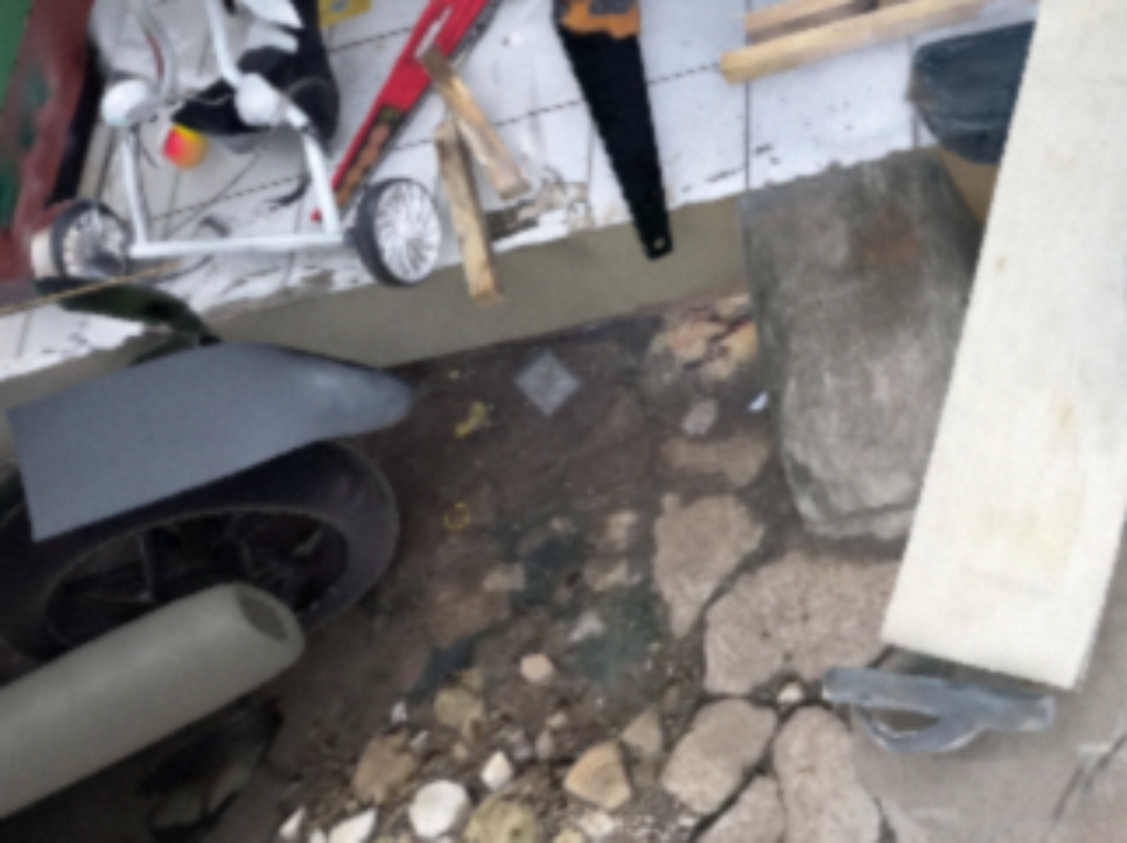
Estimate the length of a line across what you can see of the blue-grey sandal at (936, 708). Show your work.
Physical size ~ 6.8 cm
Endpoints: (931, 751), (941, 678)
Size in the image = sqrt((941 - 931)**2 + (751 - 678)**2) = 74 px
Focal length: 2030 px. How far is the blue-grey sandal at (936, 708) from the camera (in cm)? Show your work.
Depth = focal length * physical size / size in the image = 2030 * 6.8 / 74 = 186.5 cm
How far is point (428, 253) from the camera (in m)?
2.346
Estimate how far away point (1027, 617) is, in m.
1.948
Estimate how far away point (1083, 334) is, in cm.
203.3
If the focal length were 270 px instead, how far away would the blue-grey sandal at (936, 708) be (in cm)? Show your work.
Depth = focal length * physical size / size in the image = 270 * 6.8 / 74 = 24.8 cm
